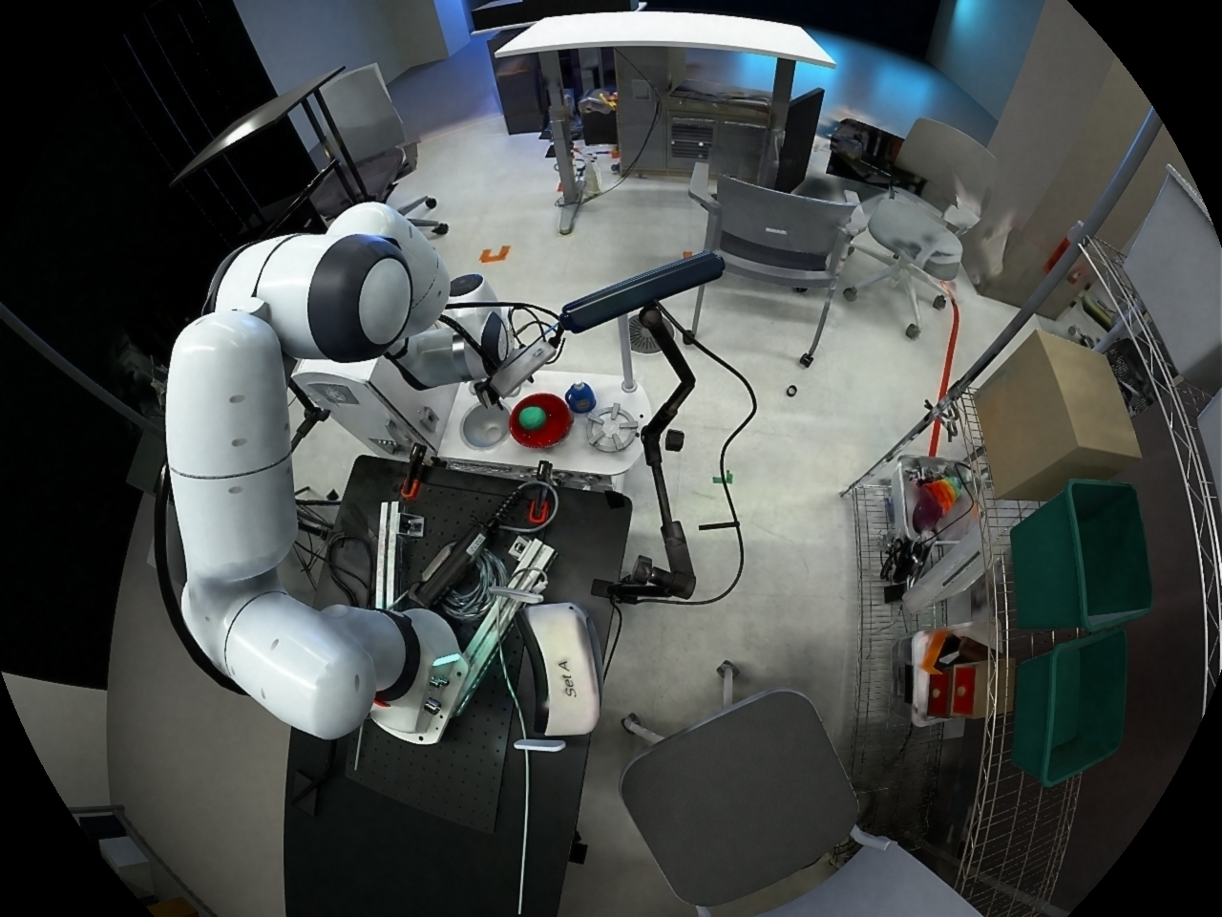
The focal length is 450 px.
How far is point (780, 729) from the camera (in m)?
0.772
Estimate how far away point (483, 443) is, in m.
1.247
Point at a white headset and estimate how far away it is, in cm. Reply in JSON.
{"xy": [564, 675], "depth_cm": 54.6}
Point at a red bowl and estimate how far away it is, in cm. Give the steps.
Position in the image: (546, 433)
Endpoints: (517, 442), (561, 398)
Size in pixels = √((561 − 517)² + (442 − 398)²) = 62 px
Real size ≈ 15.8 cm
Distance from the camera = focal length × real size ÷ size in pixels = 450 × 15.8 ÷ 62 = 114.7 cm
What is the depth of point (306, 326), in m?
0.263
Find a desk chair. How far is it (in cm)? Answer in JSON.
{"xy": [714, 799], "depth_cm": 72.1}
